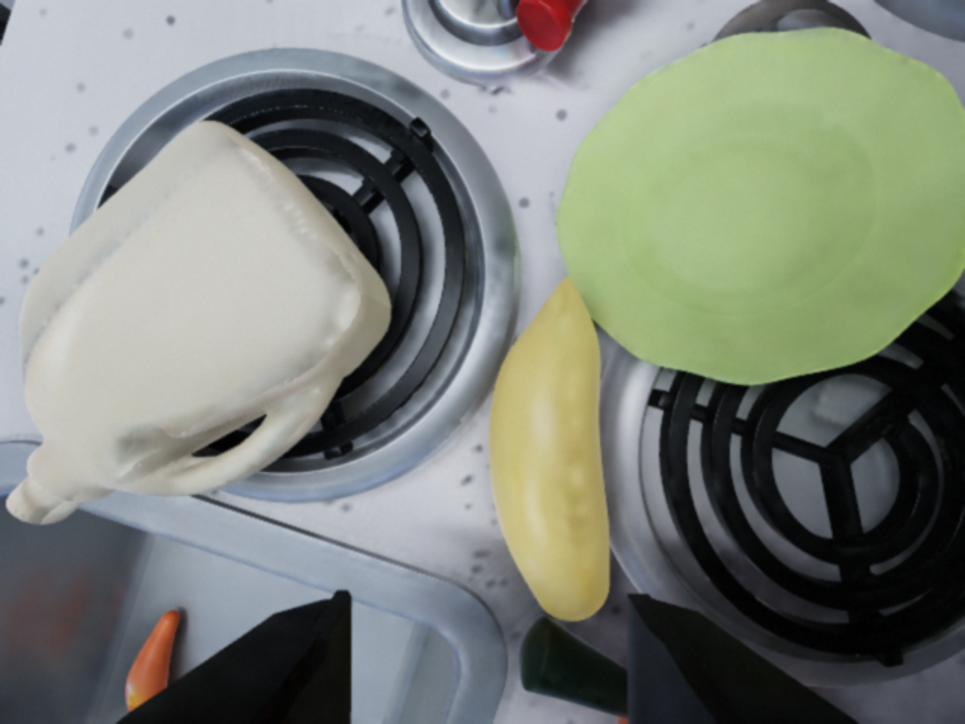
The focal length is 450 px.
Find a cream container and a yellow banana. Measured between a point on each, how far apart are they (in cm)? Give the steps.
Cream container: pixel (183, 305), depth ≈ 9.1 cm
Yellow banana: pixel (533, 457), depth ≈ 10.9 cm
Offset across the image ≈ 8.1 cm
Depth offset = 10.9 - 9.1 = 1.8 cm
Total distance = √(offset across the image² + depth offset²) = √(8.1² + 1.8²) = 8.3 cm
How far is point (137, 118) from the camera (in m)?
0.131
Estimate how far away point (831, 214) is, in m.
0.118
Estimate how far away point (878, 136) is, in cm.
11.2
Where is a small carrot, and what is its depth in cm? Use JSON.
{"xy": [143, 671], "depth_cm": 19.5}
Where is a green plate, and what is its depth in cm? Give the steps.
Position in the image: (813, 144)
Opposite edges: (759, 33), (759, 384)
Span in pixels = 384 - 33 = 351 px
Actual span ≈ 9.7 cm
Distance = focal length × actual span / span in pixels = 450 × 9.7 / 351 = 12.4 cm
